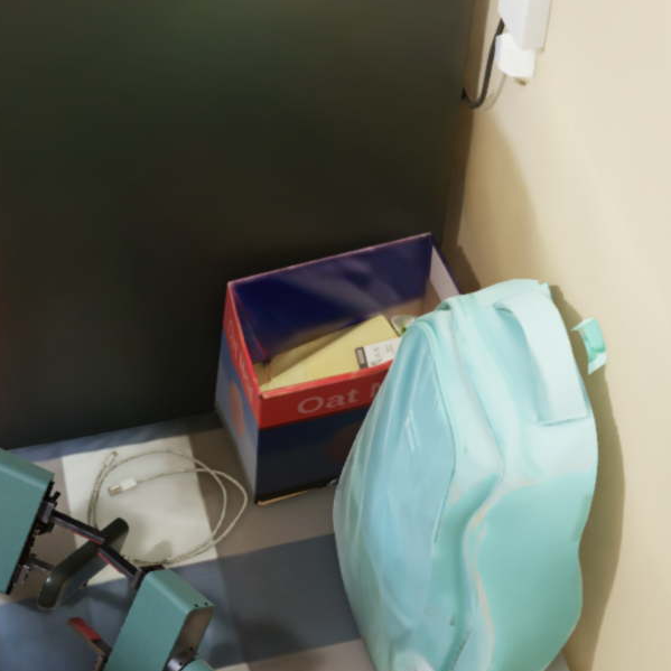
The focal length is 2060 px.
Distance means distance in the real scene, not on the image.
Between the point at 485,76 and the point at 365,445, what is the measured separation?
0.446 meters

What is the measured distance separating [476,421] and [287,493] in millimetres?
497

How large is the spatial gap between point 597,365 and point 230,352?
54.5 centimetres

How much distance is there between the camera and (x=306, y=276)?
8.341 feet

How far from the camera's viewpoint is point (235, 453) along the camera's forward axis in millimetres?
2630

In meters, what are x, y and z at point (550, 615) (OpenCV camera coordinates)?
(0.238, 0.310, 2.277)

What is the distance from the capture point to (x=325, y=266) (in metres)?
2.541

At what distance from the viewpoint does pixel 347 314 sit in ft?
8.623

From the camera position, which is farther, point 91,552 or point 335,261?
point 335,261

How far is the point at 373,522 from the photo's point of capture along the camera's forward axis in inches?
92.46

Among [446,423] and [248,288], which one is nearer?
[446,423]

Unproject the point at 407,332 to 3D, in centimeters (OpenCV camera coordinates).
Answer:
(8.0, -0.4, 229.1)

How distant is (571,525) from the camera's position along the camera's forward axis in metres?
2.160

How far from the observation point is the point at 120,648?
2.246 meters

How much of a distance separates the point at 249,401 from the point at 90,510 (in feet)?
0.852

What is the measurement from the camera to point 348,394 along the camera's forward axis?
8.019 feet

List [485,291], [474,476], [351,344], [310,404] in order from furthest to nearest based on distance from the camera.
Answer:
[351,344] > [310,404] > [485,291] > [474,476]
